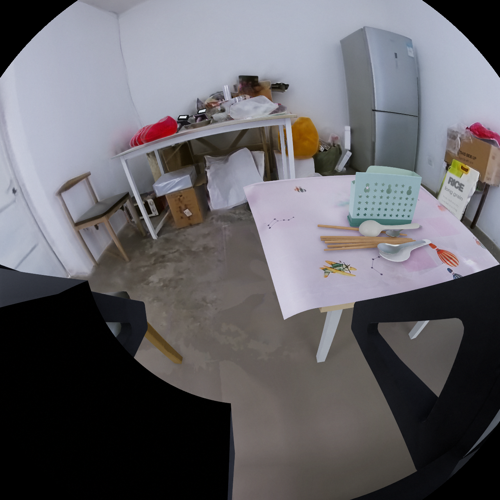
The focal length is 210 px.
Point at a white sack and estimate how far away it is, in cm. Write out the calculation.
Position in the image: (225, 175)
Edges: (223, 160), (241, 201)
Apparent span = sqrt((241 - 223)^2 + (201 - 160)^2) = 45 px
Actual span: about 37.8 cm
Distance from the camera = focal length * actual span / apparent span = 210 * 37.8 / 45 = 176.4 cm
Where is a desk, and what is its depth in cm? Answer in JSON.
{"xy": [257, 123], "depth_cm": 106.3}
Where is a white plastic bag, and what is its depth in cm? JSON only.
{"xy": [256, 105], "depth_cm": 103.5}
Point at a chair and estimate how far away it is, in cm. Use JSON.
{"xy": [93, 215], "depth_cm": 116.5}
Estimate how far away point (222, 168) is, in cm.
161.8
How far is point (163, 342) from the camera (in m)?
0.647
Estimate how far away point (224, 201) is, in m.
1.651
